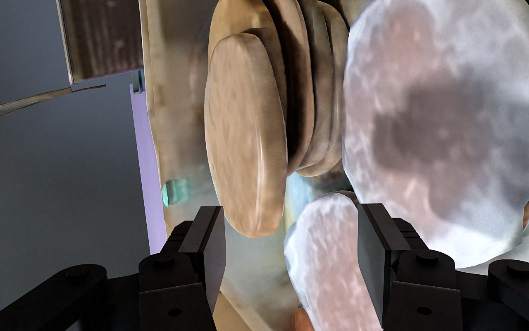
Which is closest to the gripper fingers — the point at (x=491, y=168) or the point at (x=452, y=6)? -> point at (x=491, y=168)
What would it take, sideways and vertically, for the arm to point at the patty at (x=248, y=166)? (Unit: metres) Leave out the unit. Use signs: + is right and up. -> (-0.018, +0.005)
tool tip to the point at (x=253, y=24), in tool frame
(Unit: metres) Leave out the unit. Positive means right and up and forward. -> (-0.017, +0.067, +0.095)
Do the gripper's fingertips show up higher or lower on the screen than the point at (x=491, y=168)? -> lower
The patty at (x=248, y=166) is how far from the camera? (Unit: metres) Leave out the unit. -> 0.216
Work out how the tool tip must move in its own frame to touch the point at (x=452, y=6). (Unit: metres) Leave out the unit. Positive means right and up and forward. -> (+0.052, +0.071, +0.025)
